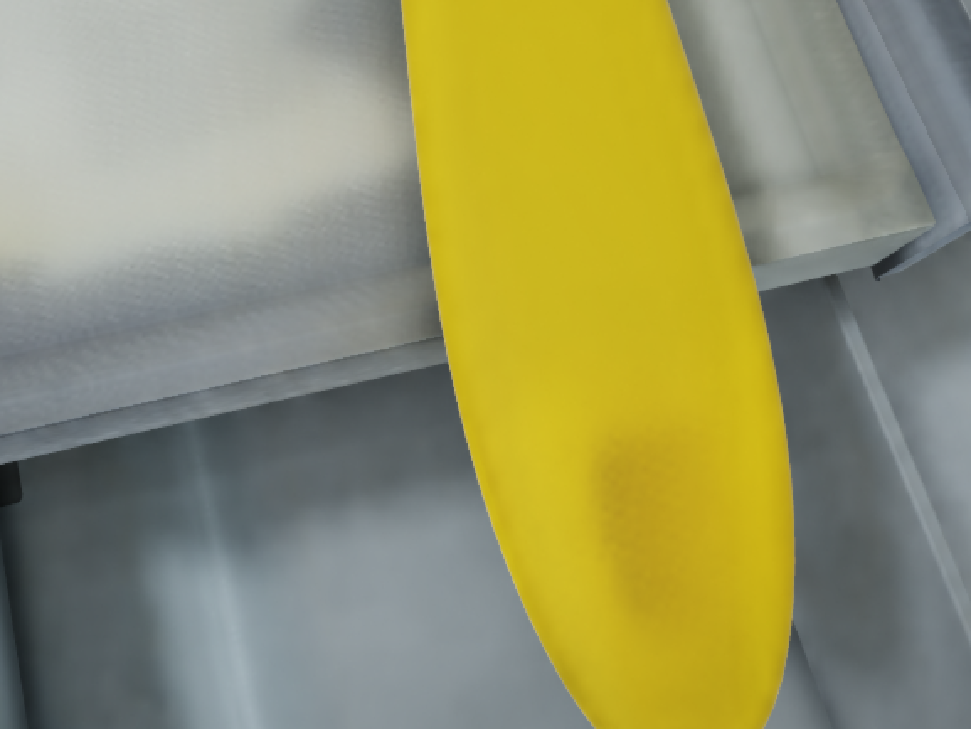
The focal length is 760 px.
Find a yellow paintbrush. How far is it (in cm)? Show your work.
Location: (598, 362)
Edges: (447, 361), (758, 299)
Apparent size = sqrt((758 - 447)**2 + (361 - 299)**2) = 317 px
Real size ~ 2.1 cm
Depth = focal length * real size / apparent size = 760 * 2.1 / 317 = 5.0 cm
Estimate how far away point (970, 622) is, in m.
0.078
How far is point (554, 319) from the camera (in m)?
0.050
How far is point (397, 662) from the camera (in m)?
0.111
